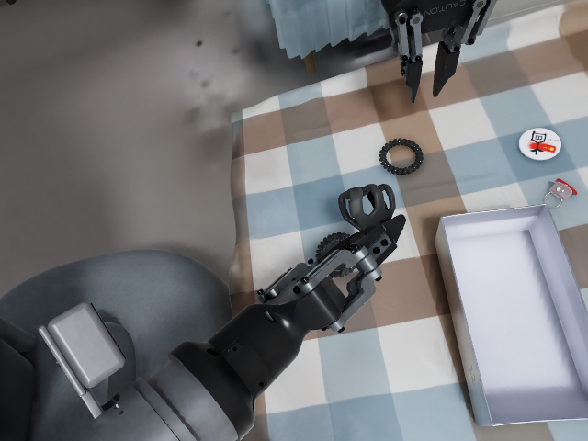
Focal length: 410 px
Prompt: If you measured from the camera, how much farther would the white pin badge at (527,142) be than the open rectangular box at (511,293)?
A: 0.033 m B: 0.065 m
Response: B

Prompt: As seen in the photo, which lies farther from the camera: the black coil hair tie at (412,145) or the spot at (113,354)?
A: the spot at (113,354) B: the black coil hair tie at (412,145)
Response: B

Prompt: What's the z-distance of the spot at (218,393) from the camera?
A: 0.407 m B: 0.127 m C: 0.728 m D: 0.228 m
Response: D

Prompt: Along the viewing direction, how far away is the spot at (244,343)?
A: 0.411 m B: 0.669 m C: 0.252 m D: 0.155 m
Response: C

